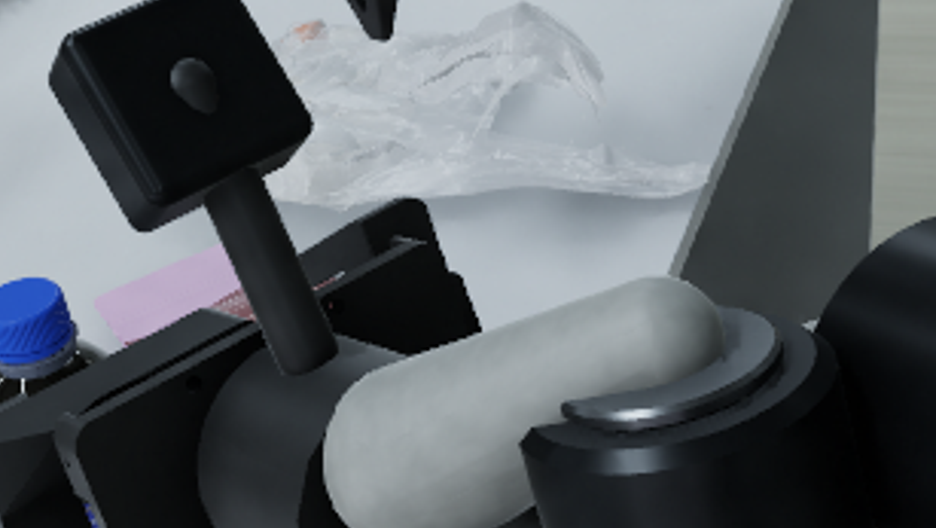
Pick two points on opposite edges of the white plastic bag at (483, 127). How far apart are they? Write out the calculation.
True size ≈ 8.9 cm
Endpoints: (479, 21), (487, 191)
Apparent size = sqrt((487 - 479)^2 + (191 - 21)^2) = 170 px
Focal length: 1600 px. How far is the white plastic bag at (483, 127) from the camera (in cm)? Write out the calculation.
Depth = focal length * true size / apparent size = 1600 * 8.9 / 170 = 83.8 cm
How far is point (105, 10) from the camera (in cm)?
117.5
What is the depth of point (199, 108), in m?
0.329
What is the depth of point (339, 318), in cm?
36.9
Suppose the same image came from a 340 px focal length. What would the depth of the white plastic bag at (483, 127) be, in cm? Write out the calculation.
Depth = focal length * true size / apparent size = 340 * 8.9 / 170 = 17.8 cm
